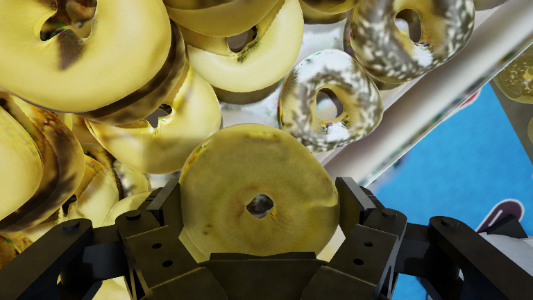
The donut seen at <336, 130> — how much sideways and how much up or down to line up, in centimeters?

right by 5.1 centimeters, then up by 2.2 centimeters

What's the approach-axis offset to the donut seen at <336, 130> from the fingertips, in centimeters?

roughly 5.0 centimeters

